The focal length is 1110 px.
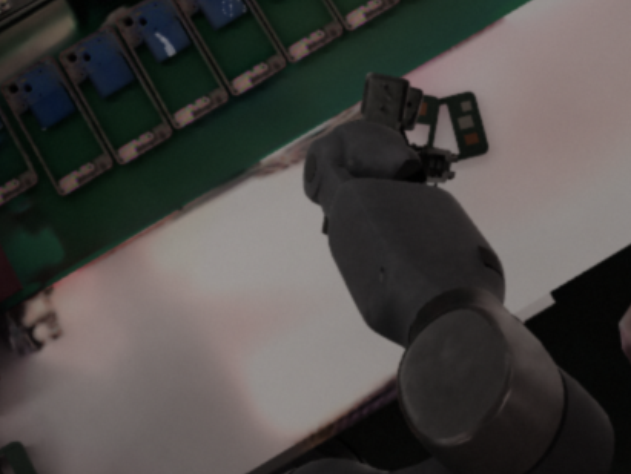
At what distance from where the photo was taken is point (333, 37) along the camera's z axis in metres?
1.32

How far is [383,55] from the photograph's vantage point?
1316mm

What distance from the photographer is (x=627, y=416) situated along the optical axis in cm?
194.7

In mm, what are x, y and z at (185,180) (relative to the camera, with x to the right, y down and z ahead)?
(-155, -68, 1329)

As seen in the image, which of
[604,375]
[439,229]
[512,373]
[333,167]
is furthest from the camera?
[604,375]

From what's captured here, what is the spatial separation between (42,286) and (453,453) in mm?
809

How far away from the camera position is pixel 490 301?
740 millimetres

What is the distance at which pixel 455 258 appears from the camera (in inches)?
31.36

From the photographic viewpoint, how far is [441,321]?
0.69 meters

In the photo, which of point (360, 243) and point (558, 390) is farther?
point (360, 243)

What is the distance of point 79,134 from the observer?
1.35 m

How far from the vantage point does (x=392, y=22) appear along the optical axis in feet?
4.33

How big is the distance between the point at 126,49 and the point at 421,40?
360mm

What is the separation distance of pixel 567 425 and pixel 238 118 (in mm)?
767

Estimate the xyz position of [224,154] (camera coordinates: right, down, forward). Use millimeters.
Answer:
(-108, -99, 1326)

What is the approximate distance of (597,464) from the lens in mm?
663

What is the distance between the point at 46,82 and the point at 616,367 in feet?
3.71

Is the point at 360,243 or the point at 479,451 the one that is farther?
the point at 360,243

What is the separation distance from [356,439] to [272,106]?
86.5 centimetres

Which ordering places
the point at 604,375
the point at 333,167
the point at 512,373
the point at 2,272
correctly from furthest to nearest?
the point at 604,375
the point at 2,272
the point at 333,167
the point at 512,373

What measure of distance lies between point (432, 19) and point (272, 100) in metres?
0.21

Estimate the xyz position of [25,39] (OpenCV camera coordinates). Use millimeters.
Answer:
(-358, -245, 1379)

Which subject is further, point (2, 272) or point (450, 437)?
point (2, 272)
